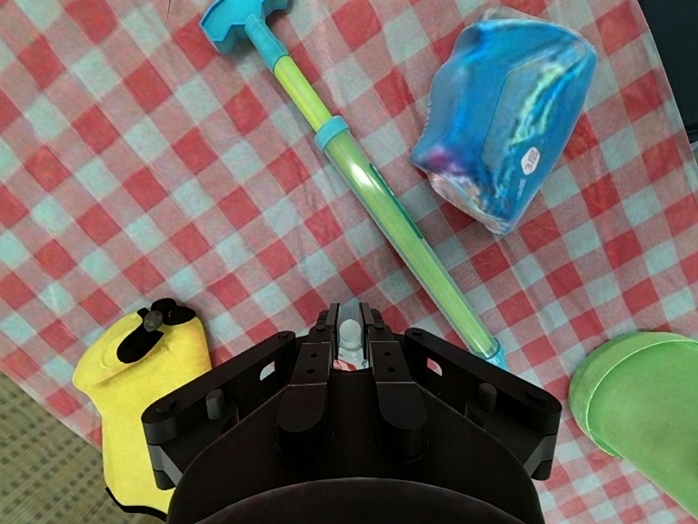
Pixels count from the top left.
Going straight from the blue pack seen at (533, 92) to the water pump seen at (403, 236) covers 129 mm.
The vector from the point at (40, 409) to the point at (528, 428) has a length of 763 mm.
From where the picture was taken, the point at (373, 359) is about 79 mm away.
Going straight from the point at (318, 365) to the point at (419, 234) covers 146 mm.
